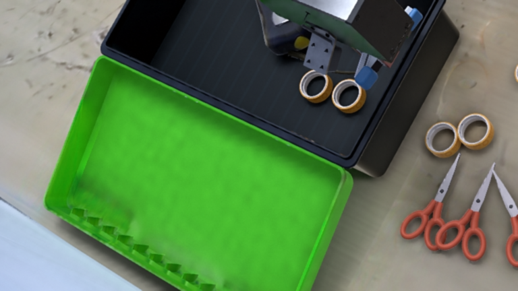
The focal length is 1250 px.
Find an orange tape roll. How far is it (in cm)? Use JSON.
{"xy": [485, 140], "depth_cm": 123.3}
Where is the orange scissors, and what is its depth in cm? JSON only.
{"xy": [514, 263], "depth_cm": 117.9}
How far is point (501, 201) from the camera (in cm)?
121.4
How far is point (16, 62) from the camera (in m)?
1.602
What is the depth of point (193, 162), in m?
1.372
